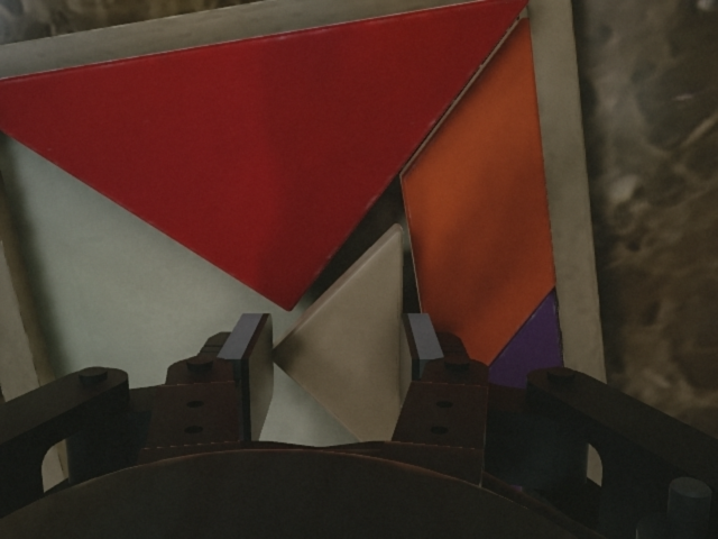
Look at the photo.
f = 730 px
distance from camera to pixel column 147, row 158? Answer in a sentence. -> The depth is 0.175 m.
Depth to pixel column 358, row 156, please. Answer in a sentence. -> It's roughly 0.176 m from the lens.
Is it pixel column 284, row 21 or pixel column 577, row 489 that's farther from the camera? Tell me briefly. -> Farther: pixel column 284, row 21
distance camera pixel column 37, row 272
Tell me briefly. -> Roughly 0.197 m.
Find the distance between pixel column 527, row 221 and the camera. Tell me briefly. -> Roughly 0.184 m from the viewpoint.
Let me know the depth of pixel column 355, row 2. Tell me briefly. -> About 0.174 m from the camera.
